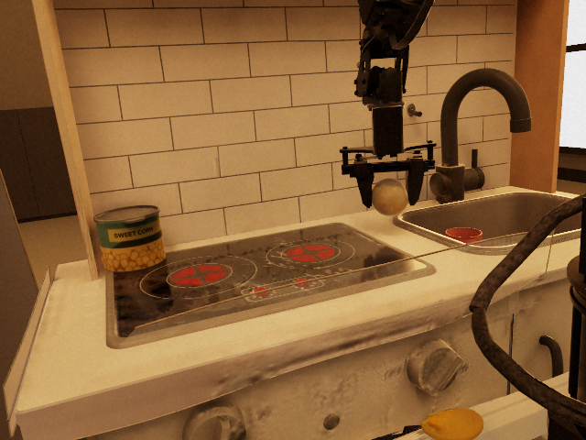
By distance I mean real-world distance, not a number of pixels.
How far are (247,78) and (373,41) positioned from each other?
0.159 m

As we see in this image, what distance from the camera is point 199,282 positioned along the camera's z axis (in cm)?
42.1

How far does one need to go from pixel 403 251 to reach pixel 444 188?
0.203 metres

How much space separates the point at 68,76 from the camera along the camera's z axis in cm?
47.9

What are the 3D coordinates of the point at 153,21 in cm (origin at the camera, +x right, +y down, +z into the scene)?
(-14.8, -21.1, 49.7)

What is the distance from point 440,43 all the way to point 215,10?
1.005 ft

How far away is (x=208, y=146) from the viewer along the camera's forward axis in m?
0.545

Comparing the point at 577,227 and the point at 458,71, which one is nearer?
the point at 577,227

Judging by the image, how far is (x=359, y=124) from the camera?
0.611 meters

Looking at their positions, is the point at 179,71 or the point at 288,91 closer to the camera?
the point at 179,71

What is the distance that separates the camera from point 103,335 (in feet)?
1.131

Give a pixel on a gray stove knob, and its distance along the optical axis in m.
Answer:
[435, 354], 0.362 m

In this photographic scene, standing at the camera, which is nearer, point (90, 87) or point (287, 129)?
point (90, 87)

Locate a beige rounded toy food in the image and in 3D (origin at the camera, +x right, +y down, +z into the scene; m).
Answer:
(384, 200), at (0.096, -0.021, 0.492)

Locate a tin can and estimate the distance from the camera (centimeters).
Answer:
(119, 236), 45.4 centimeters

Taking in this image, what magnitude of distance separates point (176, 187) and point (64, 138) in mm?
143

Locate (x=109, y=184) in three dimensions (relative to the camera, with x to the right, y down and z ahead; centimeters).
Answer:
(-20.3, -3.9, 51.5)

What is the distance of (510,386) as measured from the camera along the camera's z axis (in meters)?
0.422

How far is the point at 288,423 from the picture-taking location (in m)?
0.342

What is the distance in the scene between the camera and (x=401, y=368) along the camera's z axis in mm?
370
